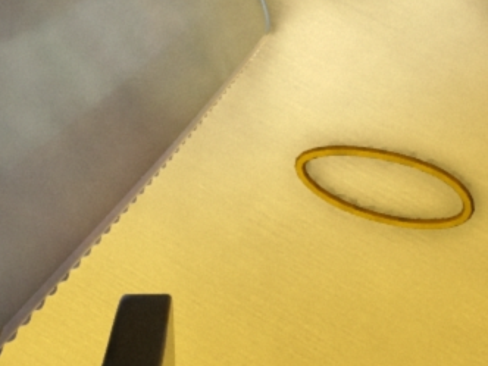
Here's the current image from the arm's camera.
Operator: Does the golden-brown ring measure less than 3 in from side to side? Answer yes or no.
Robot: yes
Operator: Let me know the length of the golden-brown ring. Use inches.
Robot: 2.5 in
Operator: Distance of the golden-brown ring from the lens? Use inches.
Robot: 16.4 in
